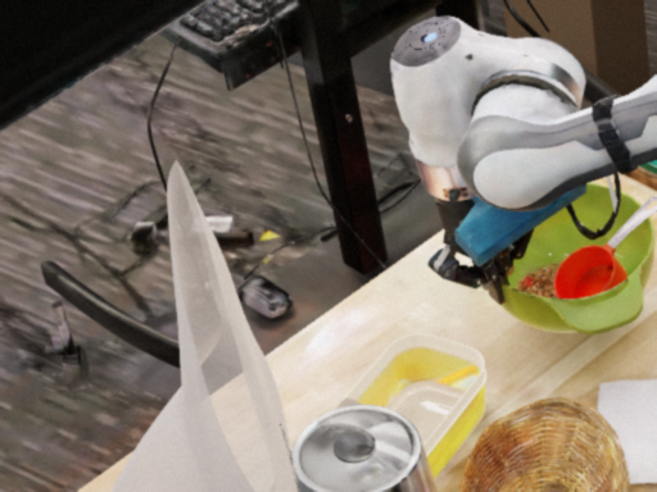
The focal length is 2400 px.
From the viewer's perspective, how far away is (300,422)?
2532 millimetres

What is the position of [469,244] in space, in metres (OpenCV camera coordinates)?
(0.135, -0.002, 2.306)

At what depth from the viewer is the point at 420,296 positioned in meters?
2.663

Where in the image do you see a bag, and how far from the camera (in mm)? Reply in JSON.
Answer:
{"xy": [243, 419], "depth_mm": 2363}

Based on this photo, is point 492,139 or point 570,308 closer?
point 492,139

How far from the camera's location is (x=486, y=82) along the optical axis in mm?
2264

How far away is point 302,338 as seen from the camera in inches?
103.77

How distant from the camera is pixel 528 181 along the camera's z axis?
2.191 meters

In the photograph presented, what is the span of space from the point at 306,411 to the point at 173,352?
127.9 cm

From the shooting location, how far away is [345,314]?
265.7 cm

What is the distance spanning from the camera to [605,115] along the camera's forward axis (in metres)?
2.144

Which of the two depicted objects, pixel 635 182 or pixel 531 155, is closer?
pixel 531 155

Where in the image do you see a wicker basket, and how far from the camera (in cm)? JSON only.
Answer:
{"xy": [611, 461], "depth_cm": 235.4}

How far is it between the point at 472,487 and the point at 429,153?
330 mm

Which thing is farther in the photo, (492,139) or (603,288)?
(603,288)

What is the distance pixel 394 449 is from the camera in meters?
2.163

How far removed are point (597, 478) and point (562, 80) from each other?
0.408 m

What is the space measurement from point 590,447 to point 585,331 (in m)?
0.122

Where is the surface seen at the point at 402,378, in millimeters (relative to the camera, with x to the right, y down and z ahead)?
(78, 140, 2529)
